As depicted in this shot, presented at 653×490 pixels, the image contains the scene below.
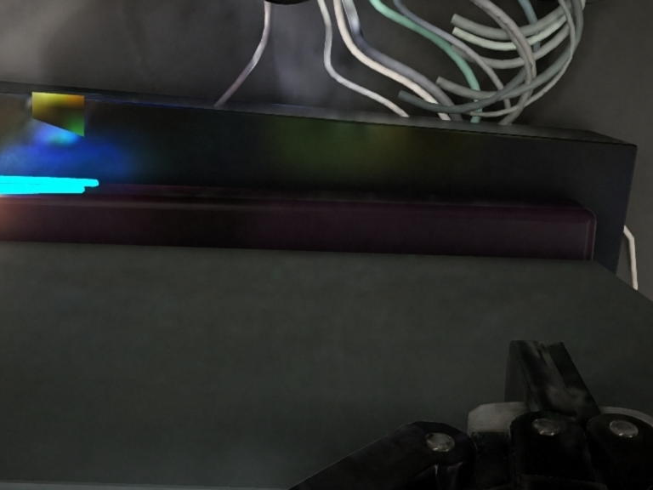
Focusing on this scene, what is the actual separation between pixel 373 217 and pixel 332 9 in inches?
6.91

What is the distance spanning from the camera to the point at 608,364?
0.22m

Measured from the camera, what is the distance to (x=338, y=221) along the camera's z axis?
1.236 ft

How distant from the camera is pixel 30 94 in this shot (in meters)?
0.41

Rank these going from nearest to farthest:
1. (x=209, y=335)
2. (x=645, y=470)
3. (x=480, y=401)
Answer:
(x=645, y=470)
(x=480, y=401)
(x=209, y=335)

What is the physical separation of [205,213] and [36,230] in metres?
0.09

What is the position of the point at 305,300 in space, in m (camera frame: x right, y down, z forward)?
(-0.008, 0.021, 0.286)

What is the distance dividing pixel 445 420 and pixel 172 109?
0.28 metres

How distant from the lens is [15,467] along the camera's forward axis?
0.15 metres

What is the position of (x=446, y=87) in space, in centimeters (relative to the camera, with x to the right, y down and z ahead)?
(7.6, -10.0, 46.8)

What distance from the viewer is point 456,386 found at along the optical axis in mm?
201

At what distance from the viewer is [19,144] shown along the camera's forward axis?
1.378 feet

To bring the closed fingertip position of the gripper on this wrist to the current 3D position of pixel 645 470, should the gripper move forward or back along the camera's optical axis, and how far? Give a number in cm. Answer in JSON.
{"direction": "back", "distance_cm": 5.8}

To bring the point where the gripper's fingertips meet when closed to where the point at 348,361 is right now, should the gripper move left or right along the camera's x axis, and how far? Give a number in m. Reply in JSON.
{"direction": "left", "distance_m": 0.040}

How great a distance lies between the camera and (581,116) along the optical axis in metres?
0.49

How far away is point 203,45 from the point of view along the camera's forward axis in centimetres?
49.2

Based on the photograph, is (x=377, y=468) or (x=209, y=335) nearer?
(x=377, y=468)

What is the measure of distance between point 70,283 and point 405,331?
0.14 metres

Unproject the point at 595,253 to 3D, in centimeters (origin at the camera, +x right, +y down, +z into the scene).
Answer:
(15.2, 0.5, 41.4)

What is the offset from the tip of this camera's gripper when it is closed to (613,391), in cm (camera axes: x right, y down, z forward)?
(3.2, 0.9, 3.1)

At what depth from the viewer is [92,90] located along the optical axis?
480mm

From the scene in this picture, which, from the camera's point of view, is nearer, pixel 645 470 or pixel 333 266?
pixel 645 470

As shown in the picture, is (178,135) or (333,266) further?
(178,135)

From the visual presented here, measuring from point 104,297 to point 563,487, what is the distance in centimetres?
22.1

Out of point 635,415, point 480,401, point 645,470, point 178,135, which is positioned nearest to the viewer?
point 645,470

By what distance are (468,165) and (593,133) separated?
0.360 feet

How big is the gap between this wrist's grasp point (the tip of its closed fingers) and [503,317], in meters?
0.10
